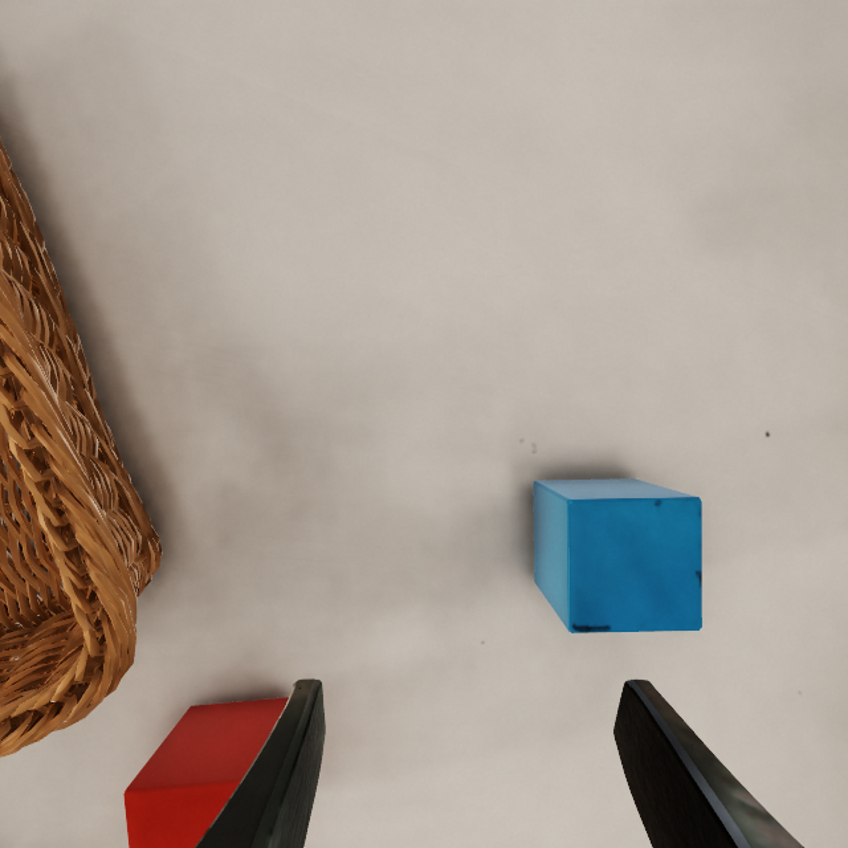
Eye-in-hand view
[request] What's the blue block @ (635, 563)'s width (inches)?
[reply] 2.6 in
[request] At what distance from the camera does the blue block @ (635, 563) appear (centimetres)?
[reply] 16.2 cm
